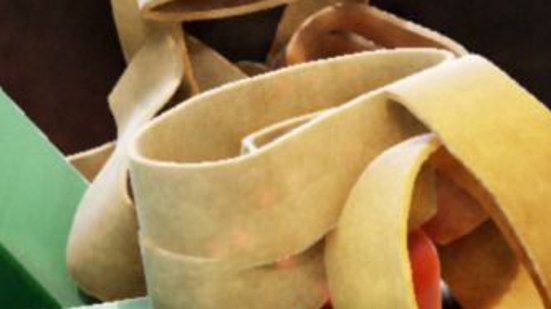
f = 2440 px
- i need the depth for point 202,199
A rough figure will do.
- 26 cm
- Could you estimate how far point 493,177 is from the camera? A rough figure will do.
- 27 cm
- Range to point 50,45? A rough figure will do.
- 33 cm
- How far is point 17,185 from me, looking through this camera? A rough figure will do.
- 29 cm
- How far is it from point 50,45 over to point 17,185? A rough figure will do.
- 5 cm
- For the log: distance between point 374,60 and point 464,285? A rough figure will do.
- 3 cm
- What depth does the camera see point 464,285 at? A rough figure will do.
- 31 cm
